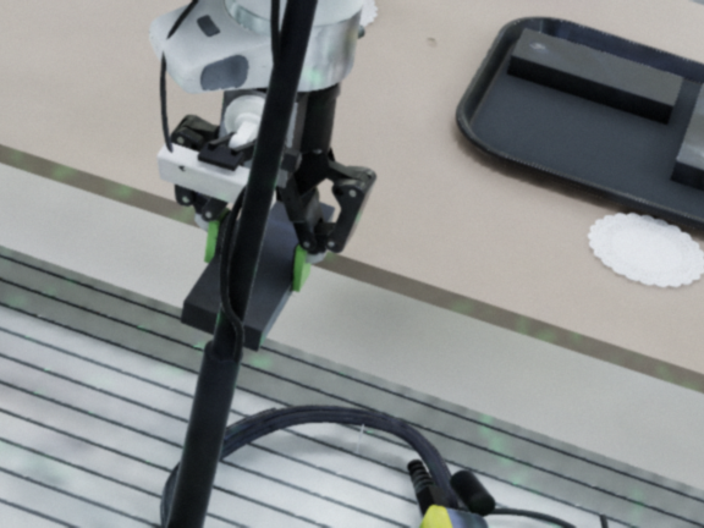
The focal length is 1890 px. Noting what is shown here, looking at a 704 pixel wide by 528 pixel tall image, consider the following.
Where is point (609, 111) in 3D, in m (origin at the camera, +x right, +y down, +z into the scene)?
(0.229, -0.136, 1.682)

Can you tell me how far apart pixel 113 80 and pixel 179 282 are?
1.290 m

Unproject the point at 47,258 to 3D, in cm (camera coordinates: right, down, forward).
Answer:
(-45.7, -0.8, 284.5)

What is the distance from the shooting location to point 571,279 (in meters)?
1.470

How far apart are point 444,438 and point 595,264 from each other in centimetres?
18.7

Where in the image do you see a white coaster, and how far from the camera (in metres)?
(649, 240), 1.532 metres

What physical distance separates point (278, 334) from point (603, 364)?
503mm

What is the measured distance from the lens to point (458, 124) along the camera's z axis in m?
1.593

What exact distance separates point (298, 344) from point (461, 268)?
1.350m

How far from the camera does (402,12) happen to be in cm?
176.6

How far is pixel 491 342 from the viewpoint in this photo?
2.877m

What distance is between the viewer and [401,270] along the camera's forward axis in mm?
1438

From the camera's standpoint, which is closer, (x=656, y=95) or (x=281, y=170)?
(x=281, y=170)

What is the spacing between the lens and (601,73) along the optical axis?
5.550 ft

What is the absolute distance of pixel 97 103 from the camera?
5.076 feet

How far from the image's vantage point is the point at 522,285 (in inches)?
57.15

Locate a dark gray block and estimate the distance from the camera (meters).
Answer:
[698, 166], 1.594 meters

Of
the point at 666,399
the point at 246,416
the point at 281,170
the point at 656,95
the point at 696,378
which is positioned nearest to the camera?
the point at 281,170

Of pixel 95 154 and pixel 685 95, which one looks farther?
pixel 685 95
